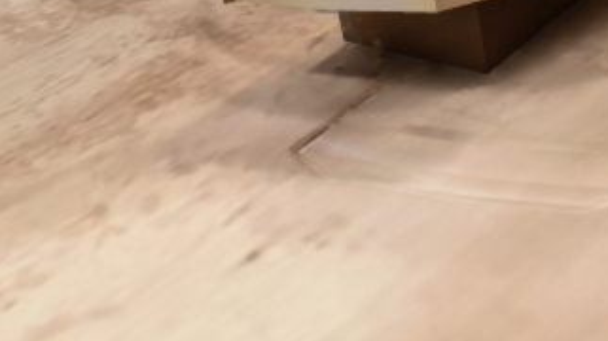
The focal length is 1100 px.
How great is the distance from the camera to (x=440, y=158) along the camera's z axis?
376 mm

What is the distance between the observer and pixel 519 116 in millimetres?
387

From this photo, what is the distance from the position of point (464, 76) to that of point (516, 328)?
0.143 metres

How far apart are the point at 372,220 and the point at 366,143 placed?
0.047 metres

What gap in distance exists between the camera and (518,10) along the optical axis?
0.419 m

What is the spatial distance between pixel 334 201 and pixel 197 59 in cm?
13.6

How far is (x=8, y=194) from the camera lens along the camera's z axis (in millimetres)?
416

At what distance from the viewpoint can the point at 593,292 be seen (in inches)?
11.98

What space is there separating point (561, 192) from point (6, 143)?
22.6cm

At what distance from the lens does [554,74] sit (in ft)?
1.330

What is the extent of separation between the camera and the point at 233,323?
1.075 ft

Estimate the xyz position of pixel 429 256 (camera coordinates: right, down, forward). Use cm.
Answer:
(3.8, 2.6, 33.3)

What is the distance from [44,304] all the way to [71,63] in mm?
171

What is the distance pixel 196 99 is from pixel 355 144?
84mm

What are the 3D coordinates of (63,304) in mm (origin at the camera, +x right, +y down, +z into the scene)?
(-75, 42, 353)

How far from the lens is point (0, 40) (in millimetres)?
537

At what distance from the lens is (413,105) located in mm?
409

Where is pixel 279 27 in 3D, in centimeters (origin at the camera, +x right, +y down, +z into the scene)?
(-1.1, -6.3, 48.7)
